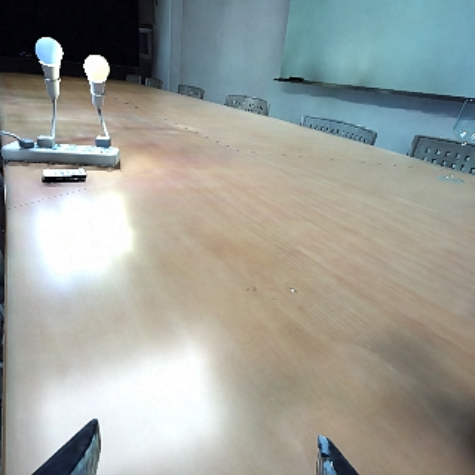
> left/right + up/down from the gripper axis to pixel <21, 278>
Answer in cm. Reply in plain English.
It's 24.4 centimeters to the left and 10.0 centimeters down.
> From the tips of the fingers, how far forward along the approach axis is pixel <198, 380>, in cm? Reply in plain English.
19.0 centimeters.
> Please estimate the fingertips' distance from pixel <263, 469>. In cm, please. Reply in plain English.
Roughly 18.9 centimeters.
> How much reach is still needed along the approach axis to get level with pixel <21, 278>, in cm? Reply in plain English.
I'd say 32.2 centimeters.
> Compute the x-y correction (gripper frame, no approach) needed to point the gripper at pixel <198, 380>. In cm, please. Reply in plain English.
In the gripper frame, pointing the fingers straight at pixel <198, 380> calls for a shift of 2.1 centimeters to the left and 13.3 centimeters down.
